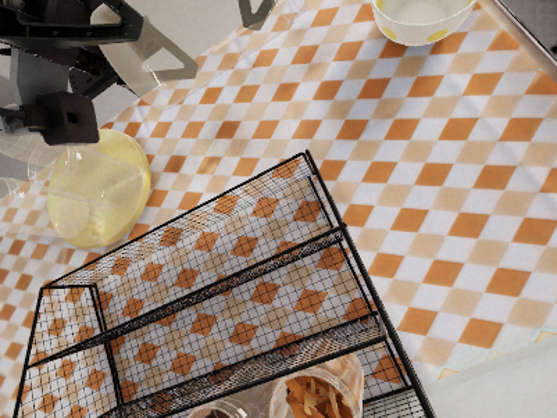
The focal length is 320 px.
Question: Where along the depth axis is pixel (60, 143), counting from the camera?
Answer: Seen from the camera, pixel (60, 143) lies at a depth of 0.255 m.

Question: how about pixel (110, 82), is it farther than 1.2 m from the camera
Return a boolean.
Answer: false

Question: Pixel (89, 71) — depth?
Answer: The camera is separated from pixel (89, 71) by 0.291 m.

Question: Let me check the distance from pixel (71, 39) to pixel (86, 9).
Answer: Going straight from pixel (71, 39) to pixel (86, 9) covers 0.084 m.

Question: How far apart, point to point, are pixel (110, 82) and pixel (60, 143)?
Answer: In the real scene, pixel (110, 82) and pixel (60, 143) are separated by 0.440 m, point to point.

